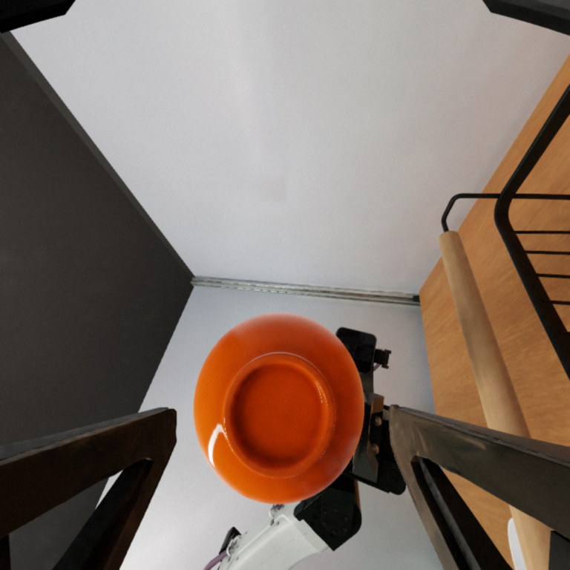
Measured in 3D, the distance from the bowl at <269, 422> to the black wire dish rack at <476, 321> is 17.2cm.
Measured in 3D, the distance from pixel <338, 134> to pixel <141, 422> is 58.1cm.
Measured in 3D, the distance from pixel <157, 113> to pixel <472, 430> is 71.1cm.
